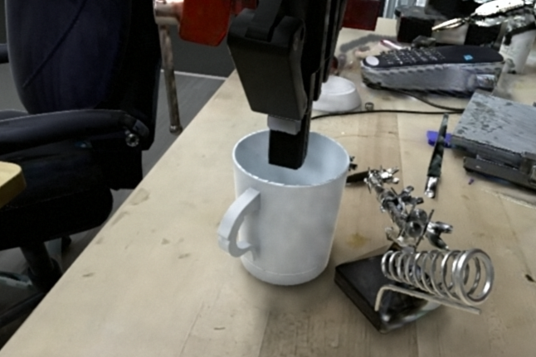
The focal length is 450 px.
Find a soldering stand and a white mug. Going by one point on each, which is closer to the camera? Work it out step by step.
Soldering stand: at (399, 280), depth ~ 24.9 cm
White mug: at (280, 249), depth ~ 28.0 cm
Comparison: 24.9 < 28.0
Answer: soldering stand
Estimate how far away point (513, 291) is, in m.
0.32
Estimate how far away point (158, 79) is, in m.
0.98
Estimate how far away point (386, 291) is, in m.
0.28
